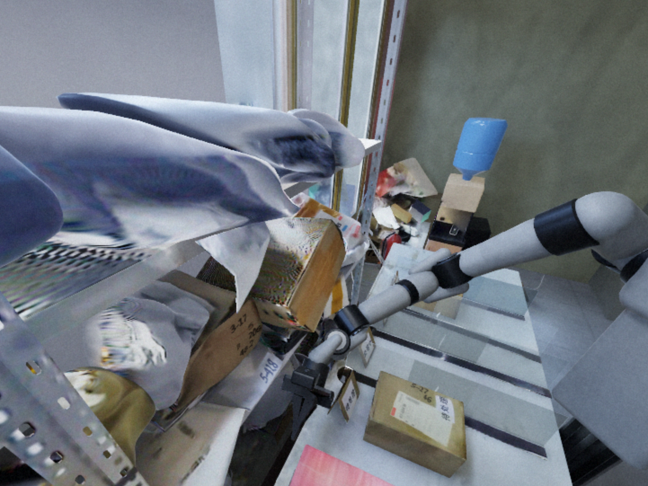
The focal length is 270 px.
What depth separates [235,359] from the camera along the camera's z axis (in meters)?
0.576

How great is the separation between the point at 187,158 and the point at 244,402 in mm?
508

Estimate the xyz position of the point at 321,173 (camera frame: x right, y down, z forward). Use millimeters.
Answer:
(-9, -115, 487)

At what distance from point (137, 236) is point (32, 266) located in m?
0.106

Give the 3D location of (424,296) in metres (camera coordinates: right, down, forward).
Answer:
(0.233, 0.133, 0.667)

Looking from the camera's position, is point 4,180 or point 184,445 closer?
point 4,180

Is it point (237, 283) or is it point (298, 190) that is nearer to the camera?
point (237, 283)

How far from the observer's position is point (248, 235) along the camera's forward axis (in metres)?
0.313

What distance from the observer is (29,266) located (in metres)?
0.234

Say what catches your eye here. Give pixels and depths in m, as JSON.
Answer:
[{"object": "clear plastic divider", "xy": [406, 326], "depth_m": 0.974}]

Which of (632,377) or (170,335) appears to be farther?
(632,377)

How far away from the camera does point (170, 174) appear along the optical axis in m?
0.257

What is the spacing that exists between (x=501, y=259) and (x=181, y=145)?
2.026 feet

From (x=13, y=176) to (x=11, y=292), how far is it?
0.097 m

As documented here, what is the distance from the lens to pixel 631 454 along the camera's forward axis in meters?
0.529

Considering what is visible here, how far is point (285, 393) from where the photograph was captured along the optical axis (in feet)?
2.609

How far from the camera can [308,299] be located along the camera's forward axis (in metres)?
0.573

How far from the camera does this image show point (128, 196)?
0.248 m
